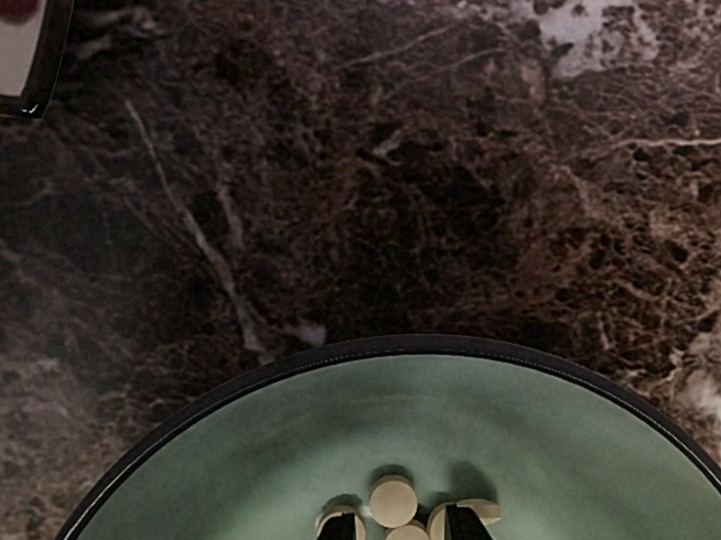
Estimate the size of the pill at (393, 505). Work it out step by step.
Actual size: about 1.3 cm
Edge pixels: (393, 474), (393, 527)
Apparent size = 527 - 474 = 53 px
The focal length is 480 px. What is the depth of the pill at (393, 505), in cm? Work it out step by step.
Distance from the camera = focal length * actual size / apparent size = 480 * 1.3 / 53 = 11.8 cm
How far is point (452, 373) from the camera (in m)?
0.091
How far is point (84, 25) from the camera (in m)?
0.125
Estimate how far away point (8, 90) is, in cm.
10.7
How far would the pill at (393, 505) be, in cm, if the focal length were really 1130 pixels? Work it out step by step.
Distance from the camera = focal length * actual size / apparent size = 1130 * 1.3 / 53 = 27.7 cm
